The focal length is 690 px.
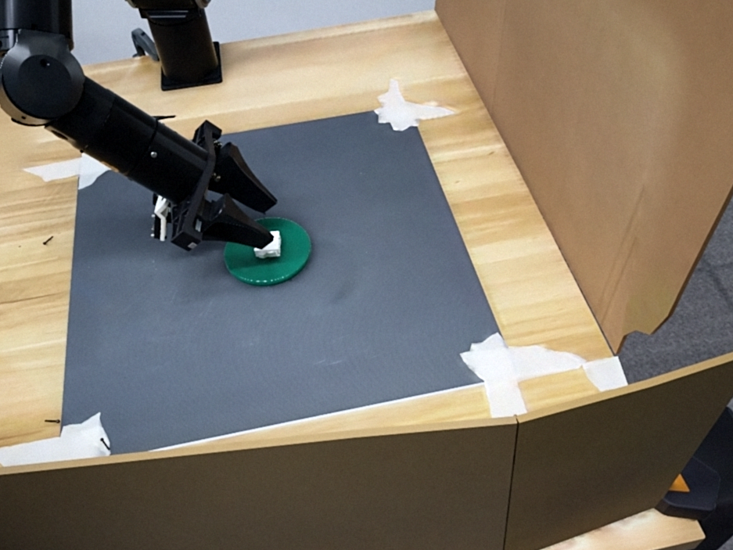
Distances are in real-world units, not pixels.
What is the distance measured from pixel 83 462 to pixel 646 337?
139.9 cm

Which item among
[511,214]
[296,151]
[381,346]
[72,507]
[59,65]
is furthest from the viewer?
[296,151]

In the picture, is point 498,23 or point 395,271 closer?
point 395,271

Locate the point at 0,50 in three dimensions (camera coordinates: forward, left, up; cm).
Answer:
(52.2, 27.7, 17.0)

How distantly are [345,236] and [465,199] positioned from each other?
0.454 ft

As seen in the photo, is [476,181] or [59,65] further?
[476,181]

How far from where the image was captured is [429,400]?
595 mm

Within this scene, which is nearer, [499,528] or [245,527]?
[245,527]

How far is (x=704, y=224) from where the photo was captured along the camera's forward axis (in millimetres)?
450

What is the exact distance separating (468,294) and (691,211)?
0.24m

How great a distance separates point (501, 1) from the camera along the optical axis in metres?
0.73

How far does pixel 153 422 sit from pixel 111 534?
0.20 meters

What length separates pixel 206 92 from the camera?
35.00 inches

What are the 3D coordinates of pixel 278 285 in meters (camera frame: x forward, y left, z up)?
(0.682, 0.087, -0.010)

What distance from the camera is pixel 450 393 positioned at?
0.60 m

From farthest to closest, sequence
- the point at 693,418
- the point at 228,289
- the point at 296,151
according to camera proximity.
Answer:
the point at 296,151 > the point at 228,289 > the point at 693,418

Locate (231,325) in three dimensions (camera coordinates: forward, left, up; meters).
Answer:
(0.654, 0.129, -0.048)

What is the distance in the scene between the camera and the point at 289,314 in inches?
25.94

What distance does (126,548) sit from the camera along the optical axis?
1.358ft

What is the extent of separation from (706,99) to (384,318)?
332 millimetres

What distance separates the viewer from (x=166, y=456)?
1.066 ft

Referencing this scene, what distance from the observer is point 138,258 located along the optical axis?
28.05 inches

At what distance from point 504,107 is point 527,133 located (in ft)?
0.22
